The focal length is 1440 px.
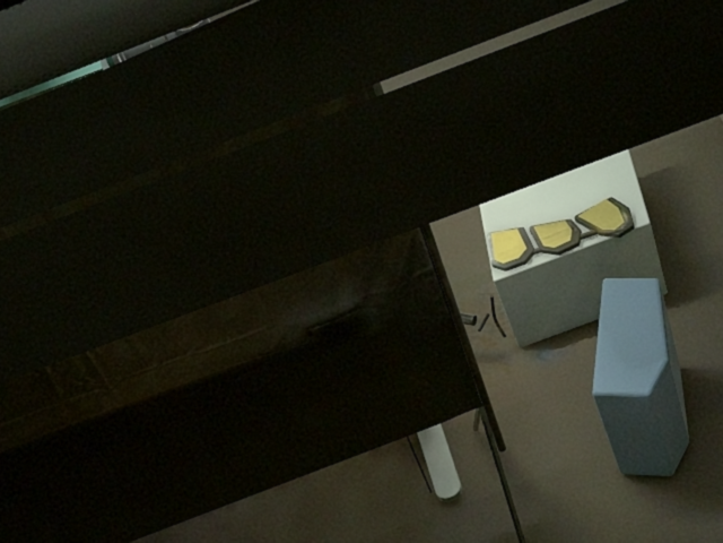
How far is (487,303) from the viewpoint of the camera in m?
4.34

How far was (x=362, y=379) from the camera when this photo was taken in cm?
344.4

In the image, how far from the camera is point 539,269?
3968 millimetres

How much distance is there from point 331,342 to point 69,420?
63.7 centimetres

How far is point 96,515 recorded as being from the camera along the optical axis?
3599 millimetres

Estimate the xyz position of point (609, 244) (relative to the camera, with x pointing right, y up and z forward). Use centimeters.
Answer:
(68.2, 7.3, 395.4)

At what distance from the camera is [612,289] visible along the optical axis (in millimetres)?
3725

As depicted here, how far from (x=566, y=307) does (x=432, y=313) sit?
0.86 meters

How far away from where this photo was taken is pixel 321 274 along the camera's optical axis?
316.8 cm

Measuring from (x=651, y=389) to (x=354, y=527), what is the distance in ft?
3.17

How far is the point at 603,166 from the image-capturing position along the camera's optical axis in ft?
13.48

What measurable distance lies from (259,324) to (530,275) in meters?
1.03

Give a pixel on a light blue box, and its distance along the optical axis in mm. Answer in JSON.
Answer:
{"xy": [634, 334], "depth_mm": 3613}

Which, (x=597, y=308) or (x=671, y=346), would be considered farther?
(x=597, y=308)

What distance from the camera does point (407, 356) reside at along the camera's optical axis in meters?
3.42

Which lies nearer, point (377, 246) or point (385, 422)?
point (377, 246)

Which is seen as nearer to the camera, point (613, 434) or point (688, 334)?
point (613, 434)

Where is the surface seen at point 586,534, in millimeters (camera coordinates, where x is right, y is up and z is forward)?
(587, -684, 3743)
